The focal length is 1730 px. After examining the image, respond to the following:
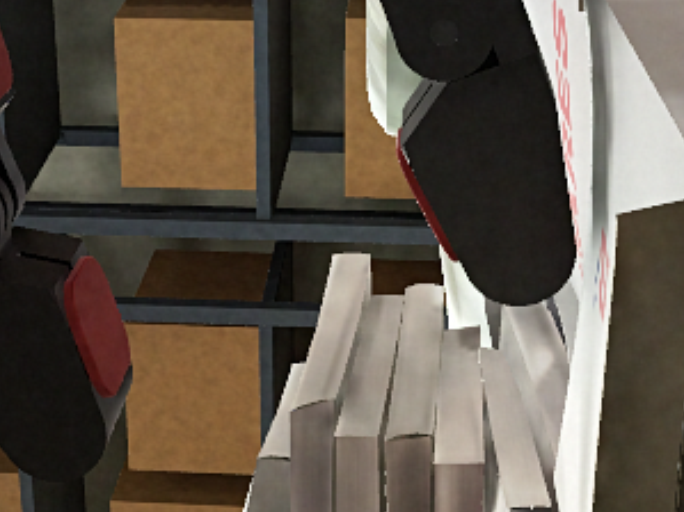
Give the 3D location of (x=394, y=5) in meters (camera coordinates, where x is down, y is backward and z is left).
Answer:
(-0.053, -0.364, -0.011)

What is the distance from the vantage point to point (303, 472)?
68.4 cm

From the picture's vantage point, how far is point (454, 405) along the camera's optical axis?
685 millimetres

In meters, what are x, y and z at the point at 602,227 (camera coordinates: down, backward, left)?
(-0.006, -0.374, -0.056)

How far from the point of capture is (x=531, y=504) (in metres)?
0.571

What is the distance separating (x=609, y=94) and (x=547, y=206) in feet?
0.142

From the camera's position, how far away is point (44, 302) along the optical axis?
15.39 inches

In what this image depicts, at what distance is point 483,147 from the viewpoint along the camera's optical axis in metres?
0.375

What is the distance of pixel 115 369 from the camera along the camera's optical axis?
0.412 meters

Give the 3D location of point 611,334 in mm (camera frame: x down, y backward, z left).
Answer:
(9, -208, -32)

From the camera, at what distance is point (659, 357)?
0.214 m

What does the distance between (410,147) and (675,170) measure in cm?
14.1

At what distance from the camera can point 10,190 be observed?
415 millimetres

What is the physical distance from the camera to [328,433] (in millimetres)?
679

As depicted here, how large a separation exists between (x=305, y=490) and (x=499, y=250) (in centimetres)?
32.3
